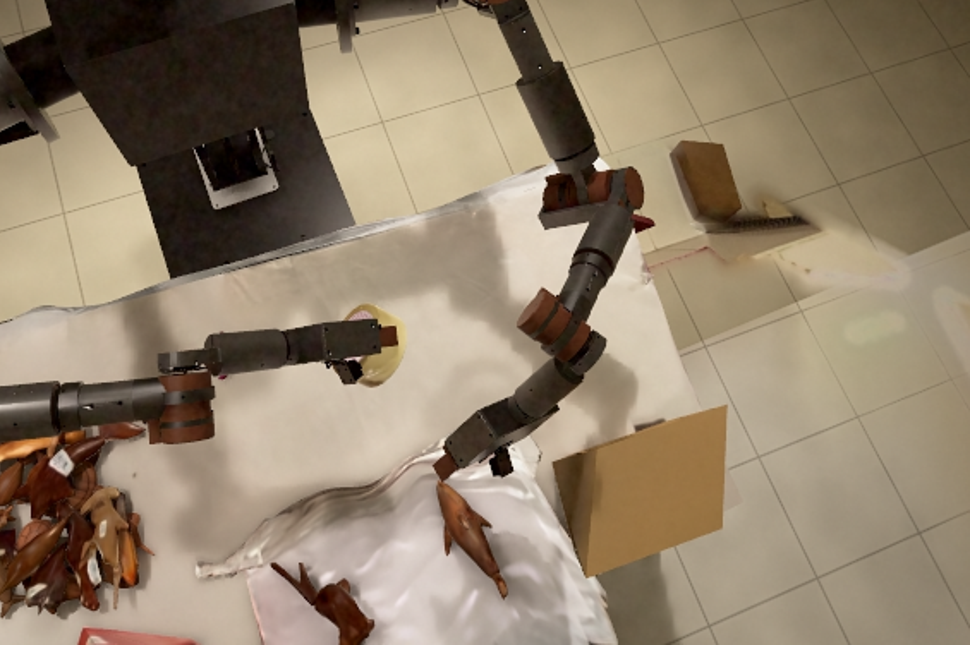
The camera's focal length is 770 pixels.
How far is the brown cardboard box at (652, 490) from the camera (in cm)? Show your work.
Real span ≈ 24.0 cm
Edges: (566, 521), (724, 465)
Span in pixels = √((724 - 566)² + (521 - 465)²) = 168 px
Depth = focal length × real span / span in pixels = 770 × 24.0 / 168 = 110.0 cm
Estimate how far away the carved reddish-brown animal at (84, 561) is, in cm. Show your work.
Real span ≈ 16.3 cm
Edges: (71, 506), (97, 609)
Span in pixels = √((97 - 71)² + (609 - 506)²) = 106 px
Depth = focal length × real span / span in pixels = 770 × 16.3 / 106 = 118.4 cm
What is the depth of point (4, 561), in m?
1.195
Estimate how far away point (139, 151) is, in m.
1.131
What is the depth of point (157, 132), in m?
1.103
